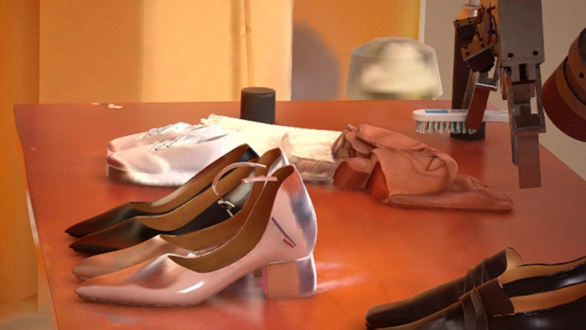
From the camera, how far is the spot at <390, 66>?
15.4 ft
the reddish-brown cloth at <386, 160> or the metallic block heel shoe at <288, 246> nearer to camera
The metallic block heel shoe
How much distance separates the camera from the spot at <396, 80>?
15.4 ft
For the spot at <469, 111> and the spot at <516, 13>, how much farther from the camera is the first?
3.4 ft
